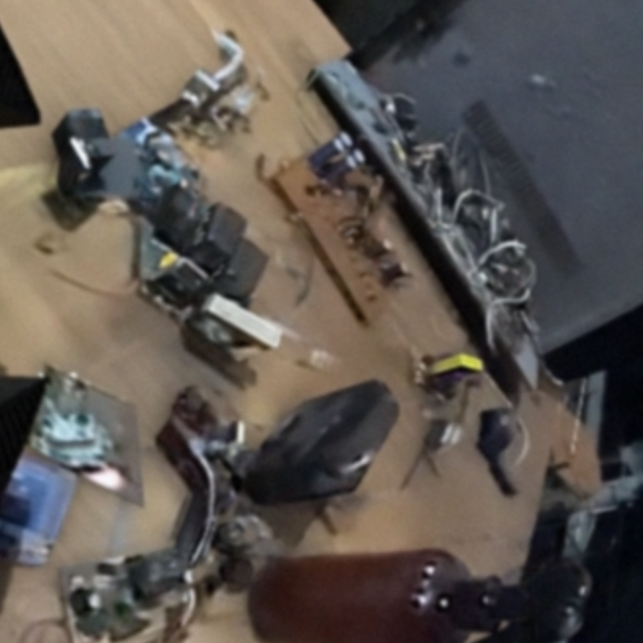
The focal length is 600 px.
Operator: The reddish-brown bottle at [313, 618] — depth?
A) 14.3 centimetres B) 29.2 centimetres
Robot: B
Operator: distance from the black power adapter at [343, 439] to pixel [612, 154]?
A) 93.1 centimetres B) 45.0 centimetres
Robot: B
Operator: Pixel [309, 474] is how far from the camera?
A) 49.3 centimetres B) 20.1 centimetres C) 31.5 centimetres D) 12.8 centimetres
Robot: C
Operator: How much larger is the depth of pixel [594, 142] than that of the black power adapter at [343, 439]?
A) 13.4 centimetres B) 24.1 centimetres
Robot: B
